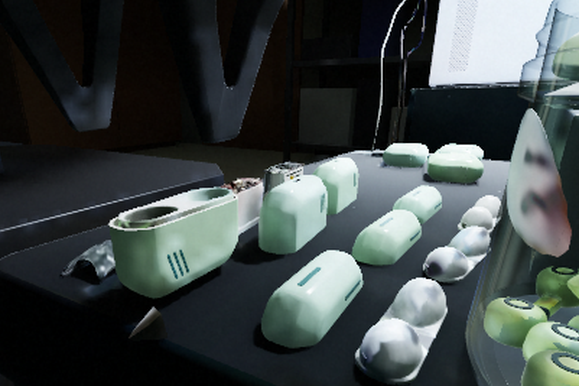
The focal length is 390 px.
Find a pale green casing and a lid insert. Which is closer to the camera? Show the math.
Pale green casing: pixel (327, 301), depth ~ 12.4 cm
Lid insert: pixel (400, 359), depth ~ 10.2 cm
Comparison: 10.2 < 12.4
Answer: lid insert
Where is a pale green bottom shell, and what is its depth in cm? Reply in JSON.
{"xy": [155, 260], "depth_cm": 12.9}
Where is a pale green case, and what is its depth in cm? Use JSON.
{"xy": [459, 171], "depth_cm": 33.2}
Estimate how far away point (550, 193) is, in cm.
7.5
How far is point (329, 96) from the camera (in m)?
1.930
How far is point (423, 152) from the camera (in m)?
0.404
